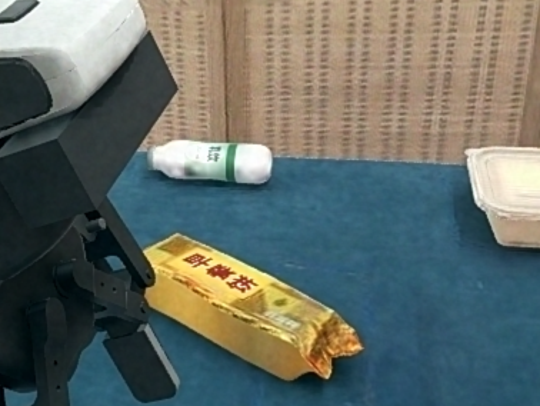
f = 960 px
1. What's the distance between the spot at (353, 126) and the yellow biscuit pack seen at (235, 310)?
a. 83.4 cm
b. 42.8 cm
c. 22.0 cm
a. 83.4 cm
2. What depth does the camera see the yellow biscuit pack seen at (235, 310) at?
a. 105.9 cm
b. 71.7 cm
c. 230.8 cm
d. 156.3 cm
b. 71.7 cm
3. What depth does the camera see the spot at (52, 230) at?
a. 16.8 cm
b. 33.6 cm
b. 33.6 cm
4. Any idea how far the spot at (403, 342) is from the spot at (293, 29)?
a. 82.9 cm
b. 41.3 cm
a. 82.9 cm
5. Tell me the distance from the viewpoint to the spot at (182, 310).
a. 75.8 cm
b. 43.7 cm
c. 131.4 cm
a. 75.8 cm
6. Who is nearer to the camera, the spot at (353, 126) or the spot at (403, 342)?
a. the spot at (353, 126)
b. the spot at (403, 342)
b. the spot at (403, 342)
7. I'd like the distance from the camera to the spot at (326, 187).
a. 166.9 cm
b. 96.3 cm
b. 96.3 cm
